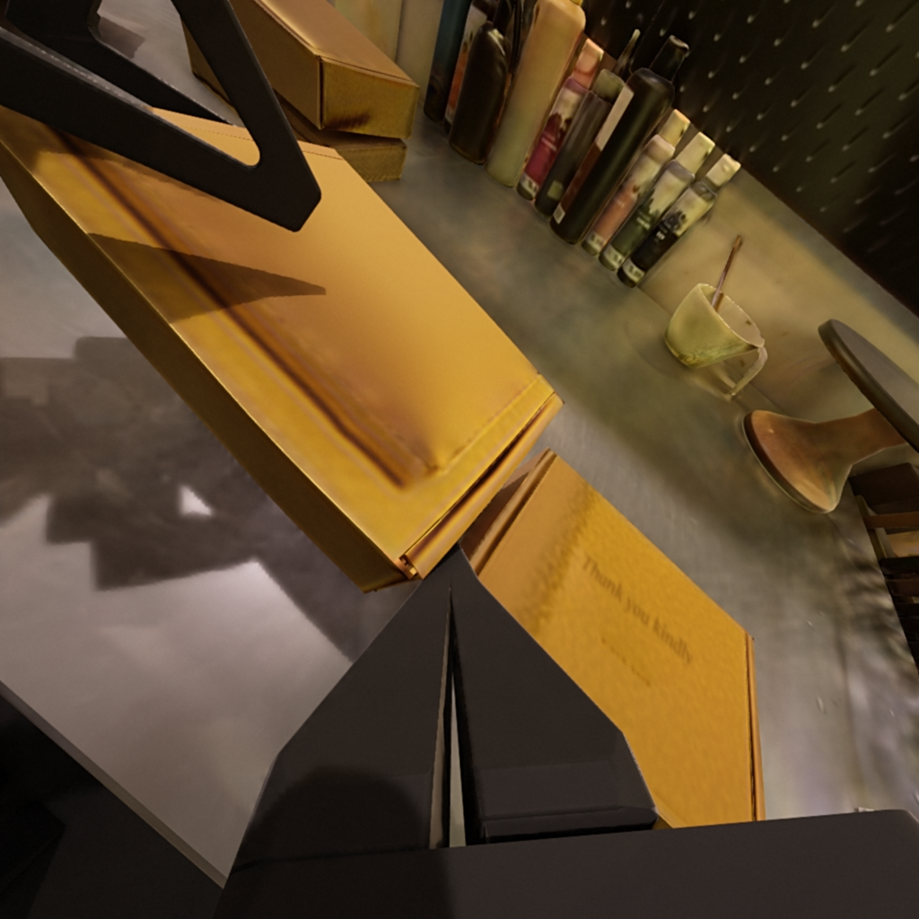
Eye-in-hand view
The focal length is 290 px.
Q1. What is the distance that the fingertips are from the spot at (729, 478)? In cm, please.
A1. About 41.5 cm from the spot at (729, 478).

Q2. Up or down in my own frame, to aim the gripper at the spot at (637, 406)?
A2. To aim directly at the spot at (637, 406), the end effector must shift, in its own frame, down.

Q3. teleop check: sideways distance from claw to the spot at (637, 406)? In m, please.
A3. For the spot at (637, 406): 0.232 m to the right.

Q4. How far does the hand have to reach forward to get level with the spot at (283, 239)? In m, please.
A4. Close to 0.052 m.

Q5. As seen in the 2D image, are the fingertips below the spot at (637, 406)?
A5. Yes.

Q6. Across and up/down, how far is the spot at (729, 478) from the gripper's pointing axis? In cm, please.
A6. Aligning the claw with the spot at (729, 478) in the gripper frame takes 34.7 cm to the right and 10.0 cm down.

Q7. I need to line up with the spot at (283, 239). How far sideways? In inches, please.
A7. Probably 2.3 in to the left.

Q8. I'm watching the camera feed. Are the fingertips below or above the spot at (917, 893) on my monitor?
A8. The fingertips appear above the spot at (917, 893) in the 2D image.

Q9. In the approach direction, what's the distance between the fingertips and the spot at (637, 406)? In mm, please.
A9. 246 mm along the approach axis.

